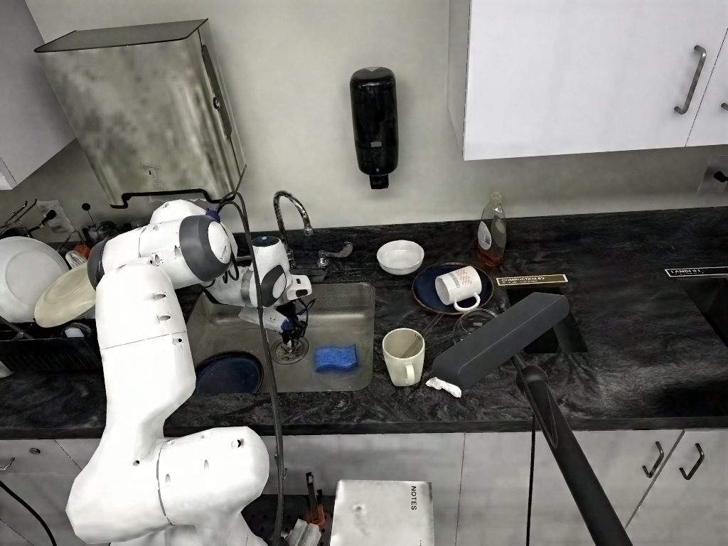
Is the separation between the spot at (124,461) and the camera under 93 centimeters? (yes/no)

Yes.

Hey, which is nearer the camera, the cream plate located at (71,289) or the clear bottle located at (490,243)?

The cream plate.

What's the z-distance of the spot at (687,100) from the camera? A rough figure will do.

81 centimeters.

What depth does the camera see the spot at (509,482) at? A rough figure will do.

116 centimeters.

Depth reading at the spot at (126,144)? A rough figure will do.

107 centimeters.

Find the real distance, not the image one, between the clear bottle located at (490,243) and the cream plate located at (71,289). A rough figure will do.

108 centimeters.

